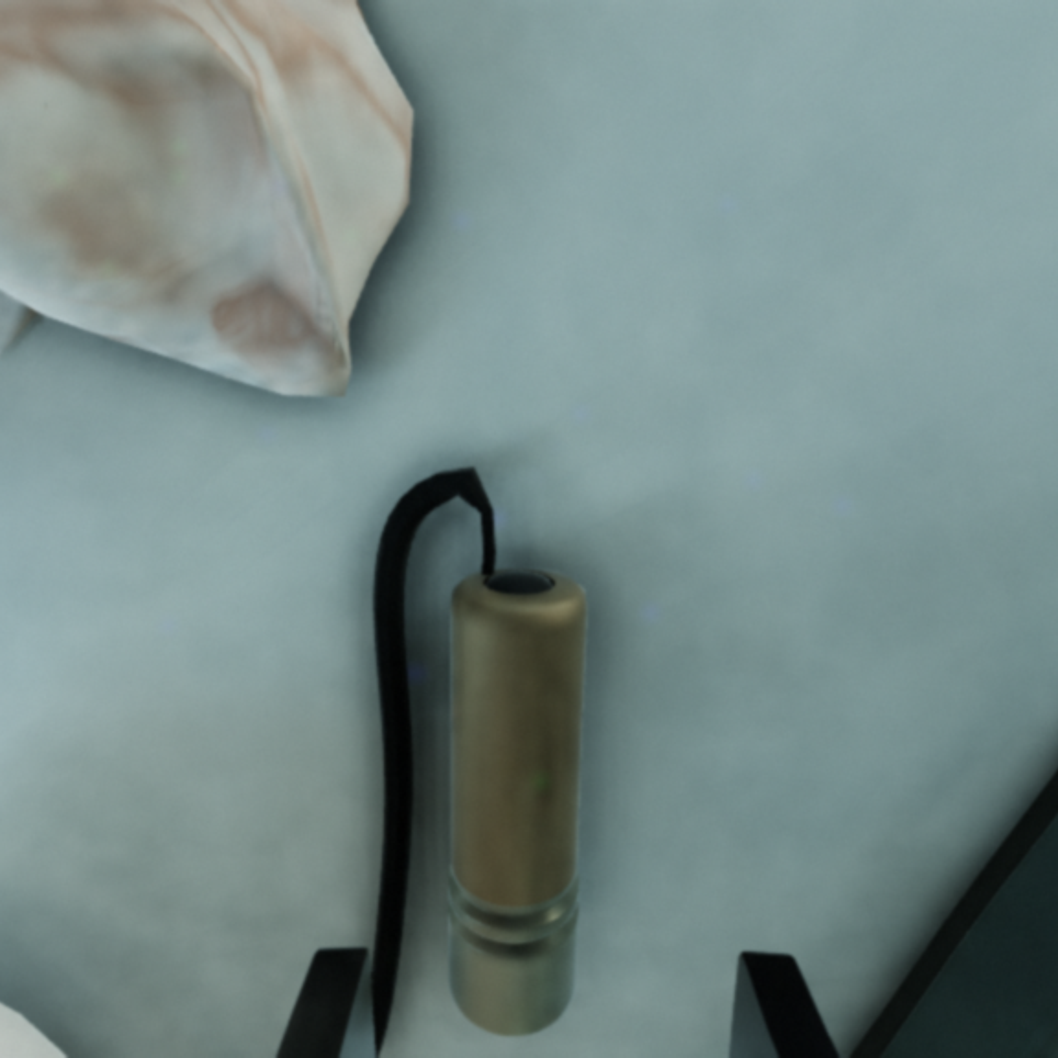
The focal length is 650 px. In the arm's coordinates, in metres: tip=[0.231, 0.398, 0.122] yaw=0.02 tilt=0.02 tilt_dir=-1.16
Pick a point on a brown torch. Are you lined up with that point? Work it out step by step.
Brown torch: pixel (496, 636)
Spot straight below the gripper: (540, 850)
Offset right in the image ≈ -0.007 m
Offset up in the image ≈ 0.041 m
Image right, in the arm's axes = (cos(yaw), sin(yaw)) = (cos(0.02), sin(0.02)) = (1.000, 0.020)
Image up, in the arm's axes = (-sin(yaw), cos(yaw)) = (-0.020, 1.000)
Move = offset right · image right + offset up · image up = -0.007 · (1.000, 0.020) + 0.041 · (-0.020, 1.000) = (-0.008, 0.041) m
Target = tip + move = (0.231, 0.398) + (-0.008, 0.041) = (0.223, 0.439) m
Distance to move = √((-0.008)² + 0.041²) = 0.042 m
Lined up (within 0.02 m)? 0.042 ≥ 0.02, so no
